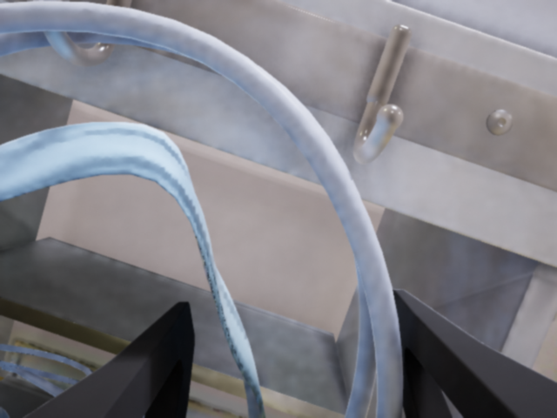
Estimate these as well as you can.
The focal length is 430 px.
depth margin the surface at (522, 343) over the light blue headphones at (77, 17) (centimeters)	6
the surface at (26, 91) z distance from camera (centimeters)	32
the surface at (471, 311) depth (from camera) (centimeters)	17
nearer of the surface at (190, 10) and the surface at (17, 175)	surface at (17, 175)
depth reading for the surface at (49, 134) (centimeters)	12
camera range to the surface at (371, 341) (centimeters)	11
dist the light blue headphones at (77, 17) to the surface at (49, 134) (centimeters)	4
